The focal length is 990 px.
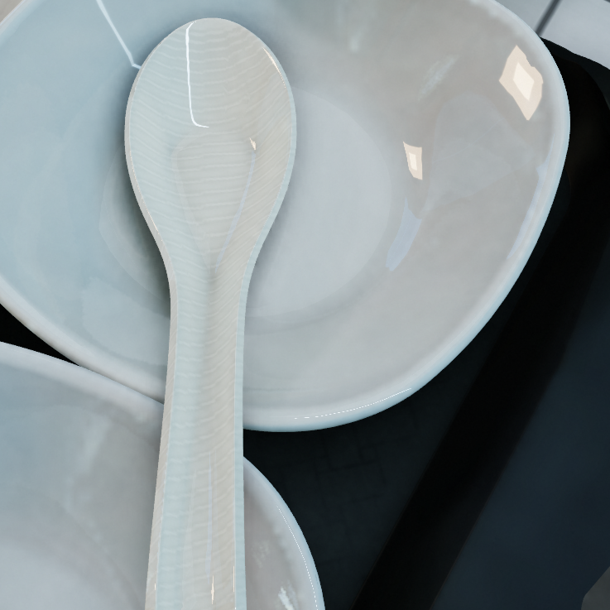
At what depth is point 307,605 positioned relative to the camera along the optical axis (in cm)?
16.7

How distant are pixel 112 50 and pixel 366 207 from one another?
72mm

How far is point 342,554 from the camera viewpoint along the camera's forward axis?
20.5cm

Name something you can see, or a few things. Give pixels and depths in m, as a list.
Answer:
- white spoon (238, 146): 0.238 m

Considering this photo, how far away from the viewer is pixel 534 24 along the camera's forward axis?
0.890 feet

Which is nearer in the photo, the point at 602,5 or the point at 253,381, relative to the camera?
the point at 253,381

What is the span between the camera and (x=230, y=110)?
241mm

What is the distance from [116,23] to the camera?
0.774ft

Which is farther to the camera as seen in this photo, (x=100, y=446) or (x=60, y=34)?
(x=60, y=34)

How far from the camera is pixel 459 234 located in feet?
0.719

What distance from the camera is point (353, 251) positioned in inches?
9.08

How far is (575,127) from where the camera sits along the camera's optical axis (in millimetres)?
246

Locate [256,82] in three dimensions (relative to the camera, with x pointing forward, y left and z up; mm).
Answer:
(239, 12, 54)

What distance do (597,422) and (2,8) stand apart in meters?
0.171

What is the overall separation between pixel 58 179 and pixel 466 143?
9.5 centimetres

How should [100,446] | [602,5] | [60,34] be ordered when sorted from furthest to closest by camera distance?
[602,5] > [60,34] > [100,446]

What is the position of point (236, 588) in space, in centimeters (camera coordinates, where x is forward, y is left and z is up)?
(14.7, 1.0, -4.1)

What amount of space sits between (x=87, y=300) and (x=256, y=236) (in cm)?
3.8
